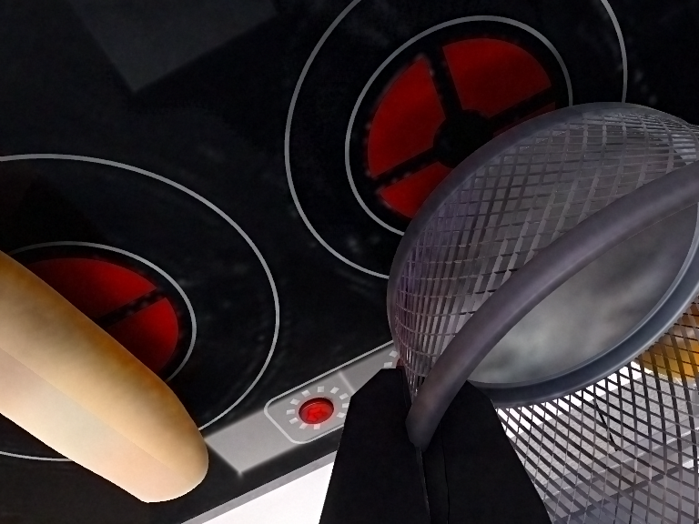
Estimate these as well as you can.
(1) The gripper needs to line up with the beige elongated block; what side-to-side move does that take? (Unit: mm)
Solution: left by 74 mm
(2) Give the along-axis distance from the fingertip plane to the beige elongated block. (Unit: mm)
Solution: about 17 mm
